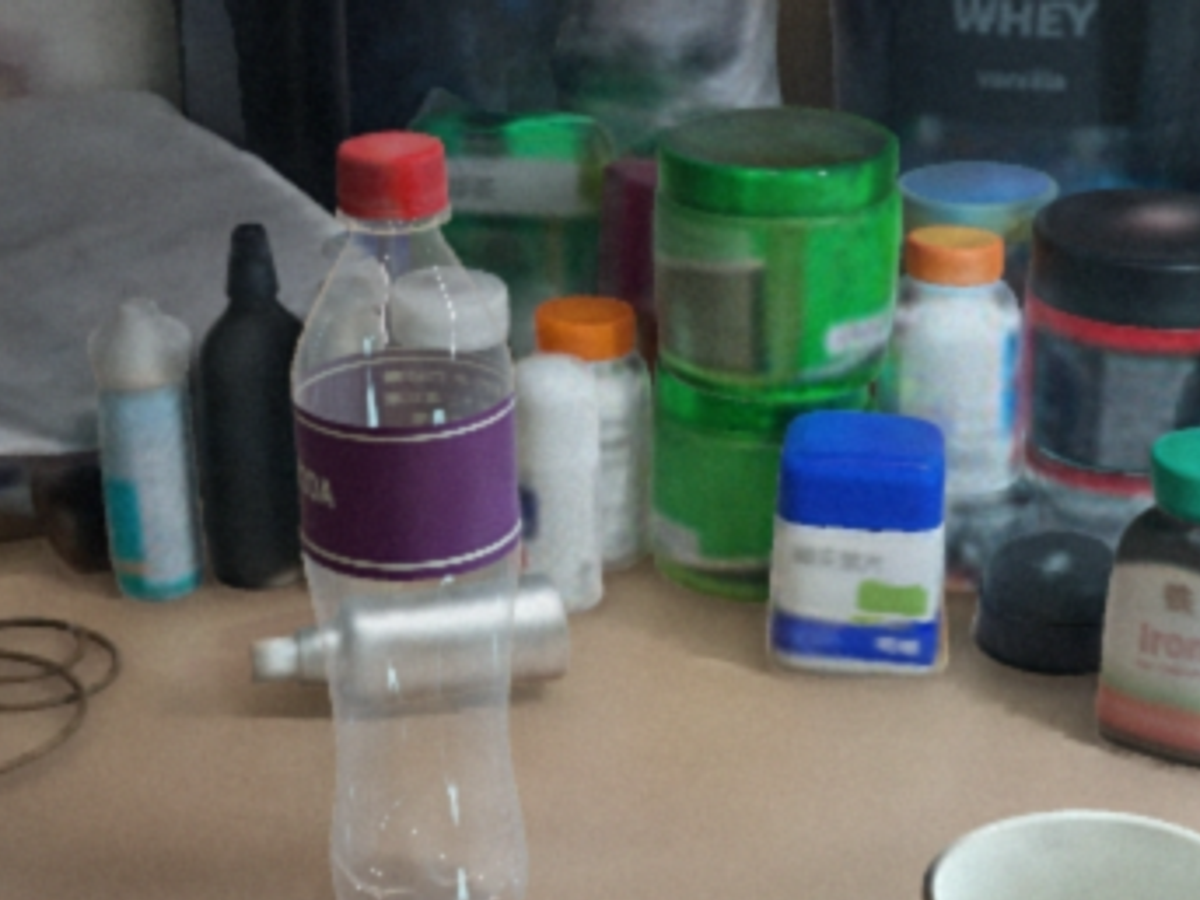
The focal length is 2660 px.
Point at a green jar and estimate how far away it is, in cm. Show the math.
Pixel: (799, 232)
Opposite edges: (655, 253), (899, 253)
Size in the image = 899 − 655 = 244 px
True size ≈ 9.4 cm
Distance = focal length × true size ÷ size in the image = 2660 × 9.4 ÷ 244 = 102.5 cm
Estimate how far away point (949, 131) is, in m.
1.192
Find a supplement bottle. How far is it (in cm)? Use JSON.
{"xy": [1191, 698], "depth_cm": 93.1}
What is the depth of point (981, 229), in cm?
111.3
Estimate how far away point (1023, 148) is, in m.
1.181
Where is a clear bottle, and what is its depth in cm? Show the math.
Pixel: (386, 520)
Opposite edges: (308, 584), (517, 573)
Size in the image = √((517 − 308)² + (584 − 573)²) = 209 px
True size ≈ 6.3 cm
Distance = focal length × true size ÷ size in the image = 2660 × 6.3 ÷ 209 = 80.2 cm
